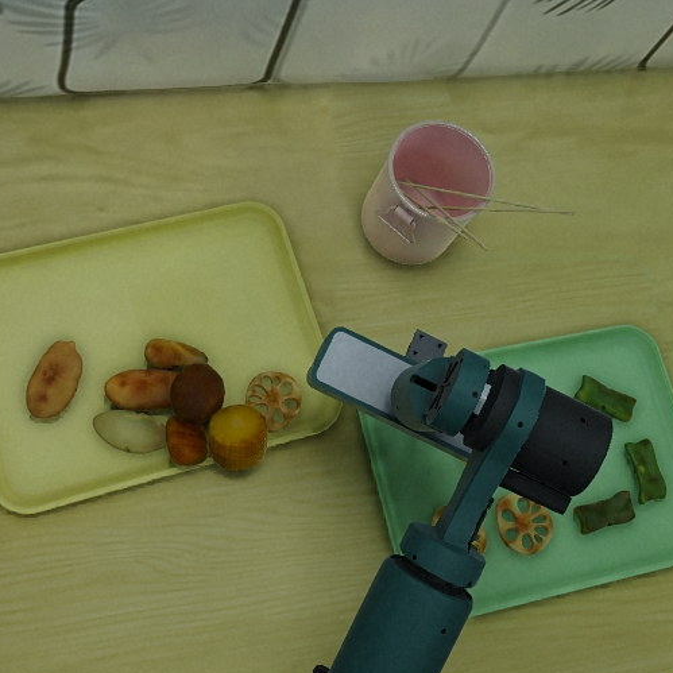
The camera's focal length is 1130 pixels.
breadth of the orange-brown oval food near (x=58, y=370)	38 millimeters
longest extent of the orange-brown oval food near (x=58, y=370)	70 millimeters
the dark brown oval food near (x=190, y=395) width	46 millimeters
